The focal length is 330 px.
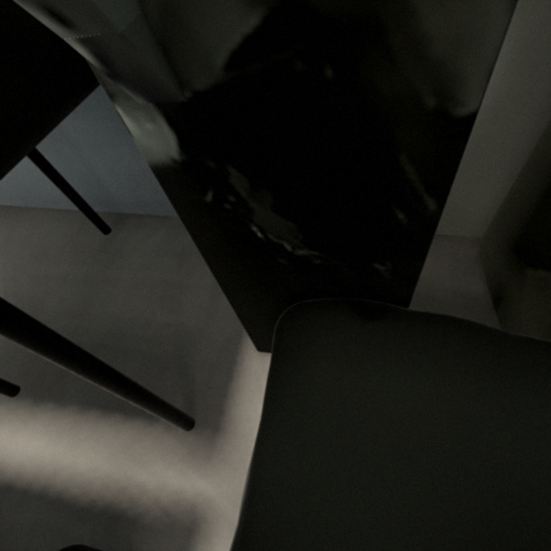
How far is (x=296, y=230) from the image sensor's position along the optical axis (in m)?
0.269

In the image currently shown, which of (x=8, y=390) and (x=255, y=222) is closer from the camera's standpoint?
(x=255, y=222)

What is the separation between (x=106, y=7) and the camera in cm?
13.3

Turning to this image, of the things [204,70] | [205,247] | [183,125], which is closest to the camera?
[204,70]

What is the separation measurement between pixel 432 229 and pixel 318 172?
9.6cm

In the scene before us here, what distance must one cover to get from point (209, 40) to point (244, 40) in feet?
0.058

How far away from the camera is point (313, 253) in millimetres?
292

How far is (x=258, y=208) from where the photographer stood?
0.256 metres

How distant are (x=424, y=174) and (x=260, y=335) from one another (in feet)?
1.109

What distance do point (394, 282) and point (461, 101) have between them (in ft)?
0.561

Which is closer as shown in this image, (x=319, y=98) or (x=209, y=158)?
(x=319, y=98)

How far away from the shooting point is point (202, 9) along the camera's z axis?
0.494 feet

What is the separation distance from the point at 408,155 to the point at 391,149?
11 millimetres

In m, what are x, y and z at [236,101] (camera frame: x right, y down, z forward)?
(-0.022, -0.097, 0.185)

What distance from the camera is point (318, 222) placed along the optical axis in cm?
25.7

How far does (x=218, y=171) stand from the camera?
23.1 cm

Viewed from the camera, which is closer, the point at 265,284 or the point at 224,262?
the point at 224,262

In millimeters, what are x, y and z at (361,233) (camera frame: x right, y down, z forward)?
(67, -33, 258)

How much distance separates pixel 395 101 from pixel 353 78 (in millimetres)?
25

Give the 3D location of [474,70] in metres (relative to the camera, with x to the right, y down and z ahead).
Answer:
(0.091, -0.094, 0.151)

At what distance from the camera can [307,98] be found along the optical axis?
0.579ft

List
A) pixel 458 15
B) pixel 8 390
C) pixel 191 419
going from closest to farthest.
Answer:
pixel 458 15 < pixel 191 419 < pixel 8 390

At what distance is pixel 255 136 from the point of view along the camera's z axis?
0.663ft
